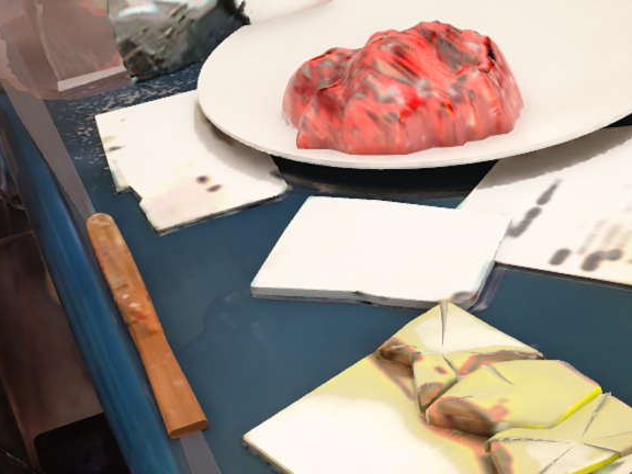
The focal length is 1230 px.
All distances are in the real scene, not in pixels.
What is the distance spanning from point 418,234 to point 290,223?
5.9 cm

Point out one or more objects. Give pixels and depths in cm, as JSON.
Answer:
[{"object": "flat white sheet", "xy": [221, 170], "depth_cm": 59.8}, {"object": "brown wooden spatula", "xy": [168, 382], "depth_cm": 45.3}, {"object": "red meat", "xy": [455, 70], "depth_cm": 57.2}]

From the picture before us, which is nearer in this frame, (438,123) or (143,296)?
(143,296)

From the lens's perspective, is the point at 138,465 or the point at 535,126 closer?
the point at 138,465

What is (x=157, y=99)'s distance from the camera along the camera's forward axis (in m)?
0.691

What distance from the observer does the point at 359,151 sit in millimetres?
562

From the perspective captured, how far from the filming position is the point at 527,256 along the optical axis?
0.495 meters

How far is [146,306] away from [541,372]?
0.550 feet

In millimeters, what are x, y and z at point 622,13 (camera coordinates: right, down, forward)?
(165, -120, 667)

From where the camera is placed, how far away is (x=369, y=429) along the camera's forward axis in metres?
0.416

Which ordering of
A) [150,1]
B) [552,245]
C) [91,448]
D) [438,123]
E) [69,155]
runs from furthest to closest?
1. [91,448]
2. [150,1]
3. [69,155]
4. [438,123]
5. [552,245]

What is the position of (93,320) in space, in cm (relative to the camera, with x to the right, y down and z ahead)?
(-9.1, 3.4, 50.5)

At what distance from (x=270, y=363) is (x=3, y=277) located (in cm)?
93.0

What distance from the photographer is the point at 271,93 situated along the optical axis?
0.652 m

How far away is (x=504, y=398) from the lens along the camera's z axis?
0.405m

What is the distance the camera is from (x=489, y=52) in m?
0.586

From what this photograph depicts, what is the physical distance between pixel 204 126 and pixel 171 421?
0.244 metres

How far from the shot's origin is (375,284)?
1.604ft
